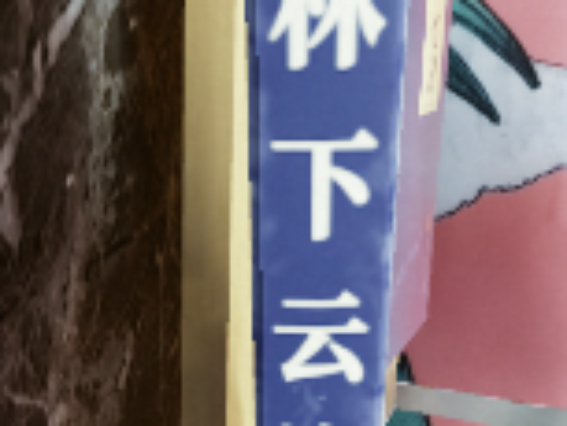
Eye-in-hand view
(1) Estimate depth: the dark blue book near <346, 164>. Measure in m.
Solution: 0.049m.
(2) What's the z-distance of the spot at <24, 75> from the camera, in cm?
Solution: 20.2cm.
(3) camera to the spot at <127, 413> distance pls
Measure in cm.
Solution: 25.8cm.
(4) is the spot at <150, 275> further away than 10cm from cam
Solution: Yes.
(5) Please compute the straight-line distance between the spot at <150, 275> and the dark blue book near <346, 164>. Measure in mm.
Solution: 220mm.
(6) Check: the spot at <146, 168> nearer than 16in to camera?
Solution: Yes.
